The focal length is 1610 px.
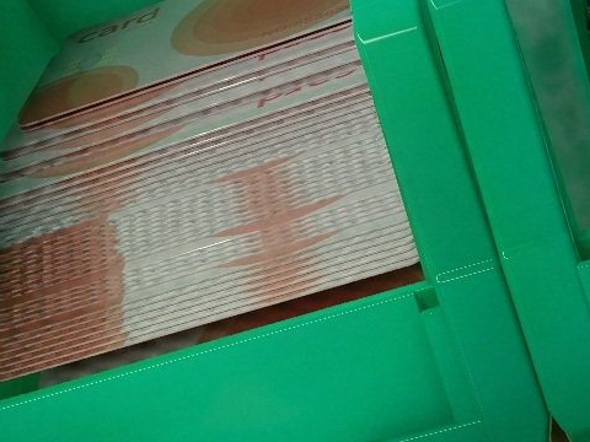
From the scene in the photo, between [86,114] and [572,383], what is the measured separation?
146 mm

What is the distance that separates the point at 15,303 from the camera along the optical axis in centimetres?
30.5

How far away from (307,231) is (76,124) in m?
0.070

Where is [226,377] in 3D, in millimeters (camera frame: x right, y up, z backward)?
(-10, -24, -241)

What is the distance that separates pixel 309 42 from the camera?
0.324 m

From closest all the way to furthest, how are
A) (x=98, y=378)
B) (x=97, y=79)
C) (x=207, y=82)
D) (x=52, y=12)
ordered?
(x=98, y=378) < (x=207, y=82) < (x=97, y=79) < (x=52, y=12)

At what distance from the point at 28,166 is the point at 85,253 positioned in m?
0.032

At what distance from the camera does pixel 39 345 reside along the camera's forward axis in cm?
29.6

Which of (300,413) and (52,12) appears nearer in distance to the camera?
(300,413)

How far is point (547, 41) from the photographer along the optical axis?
259 mm

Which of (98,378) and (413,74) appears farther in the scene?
(98,378)

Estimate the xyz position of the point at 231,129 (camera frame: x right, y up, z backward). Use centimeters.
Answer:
(-1.2, 1.8, -31.2)

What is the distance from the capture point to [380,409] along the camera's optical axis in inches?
9.30

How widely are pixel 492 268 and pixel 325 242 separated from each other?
6.1 centimetres

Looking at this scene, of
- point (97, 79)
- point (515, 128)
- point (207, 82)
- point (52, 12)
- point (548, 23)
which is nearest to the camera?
point (515, 128)

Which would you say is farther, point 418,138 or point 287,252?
point 287,252

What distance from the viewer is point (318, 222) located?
28.9cm

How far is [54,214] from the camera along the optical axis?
1.044 ft

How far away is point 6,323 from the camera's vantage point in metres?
0.303

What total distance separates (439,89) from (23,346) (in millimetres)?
109

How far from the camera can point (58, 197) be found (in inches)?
12.58

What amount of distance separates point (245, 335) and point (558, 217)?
0.050 metres

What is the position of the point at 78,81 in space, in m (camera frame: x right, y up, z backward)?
(-0.048, 0.031, -0.351)
